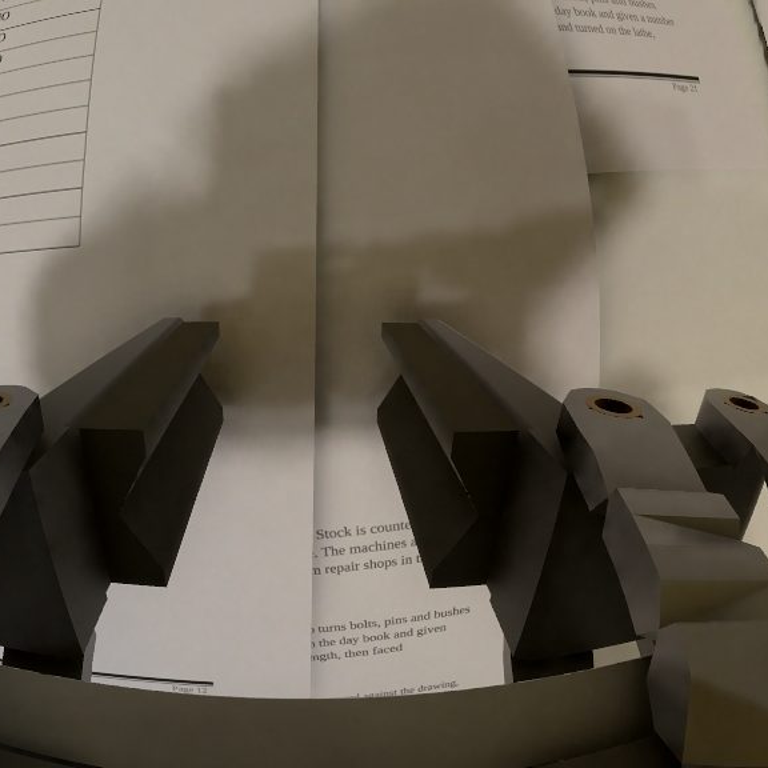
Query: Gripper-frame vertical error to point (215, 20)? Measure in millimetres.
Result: Move the gripper 82 millimetres up.
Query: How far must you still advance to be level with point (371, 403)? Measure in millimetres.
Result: Approx. 13 millimetres.
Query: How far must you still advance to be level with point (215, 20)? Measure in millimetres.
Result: Approx. 25 millimetres.
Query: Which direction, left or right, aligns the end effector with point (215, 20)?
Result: My answer: left.
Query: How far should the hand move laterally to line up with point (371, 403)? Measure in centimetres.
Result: Just about 1.7 centimetres to the right.
